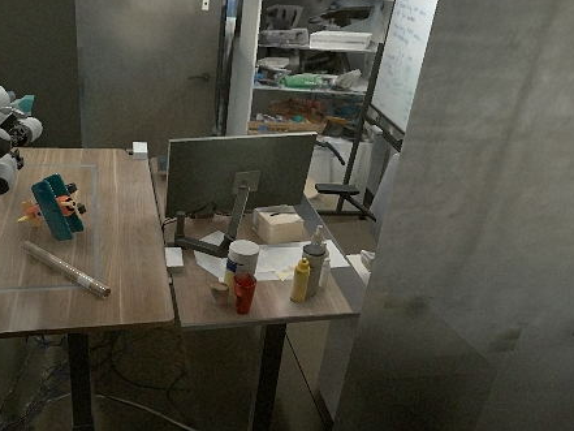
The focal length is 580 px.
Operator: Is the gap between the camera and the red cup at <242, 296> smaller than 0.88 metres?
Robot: No
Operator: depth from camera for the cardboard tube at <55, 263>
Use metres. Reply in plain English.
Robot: The cardboard tube at <55, 263> has a depth from the camera of 2.07 metres.
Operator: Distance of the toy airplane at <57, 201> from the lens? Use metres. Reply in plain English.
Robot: In camera coordinates, the toy airplane at <57, 201> has a depth of 2.19 metres.
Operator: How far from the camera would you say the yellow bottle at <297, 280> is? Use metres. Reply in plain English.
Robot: From the lens, the yellow bottle at <297, 280> is about 2.11 metres away.
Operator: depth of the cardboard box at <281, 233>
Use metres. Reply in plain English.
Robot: The depth of the cardboard box at <281, 233> is 2.51 metres.
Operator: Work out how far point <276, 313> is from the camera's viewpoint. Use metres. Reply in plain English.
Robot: The camera depth at point <276, 313> is 2.10 metres.
